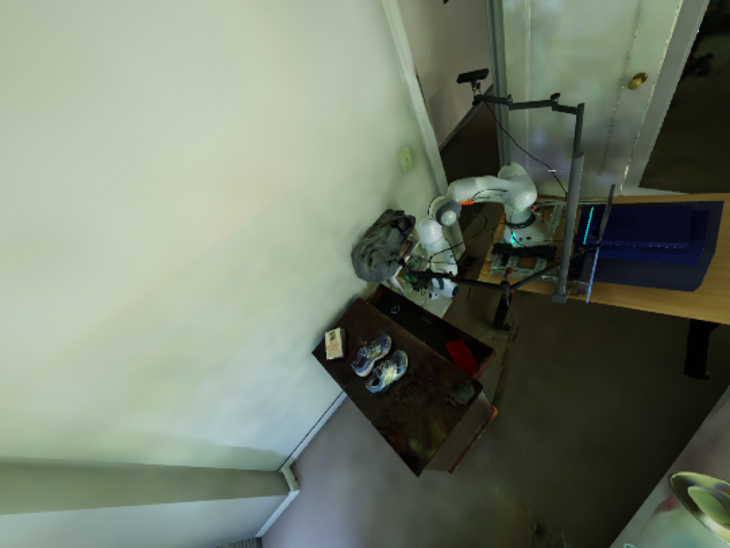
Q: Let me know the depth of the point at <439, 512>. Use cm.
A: 160
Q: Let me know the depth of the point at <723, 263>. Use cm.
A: 114
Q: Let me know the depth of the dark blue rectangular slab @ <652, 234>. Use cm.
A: 107
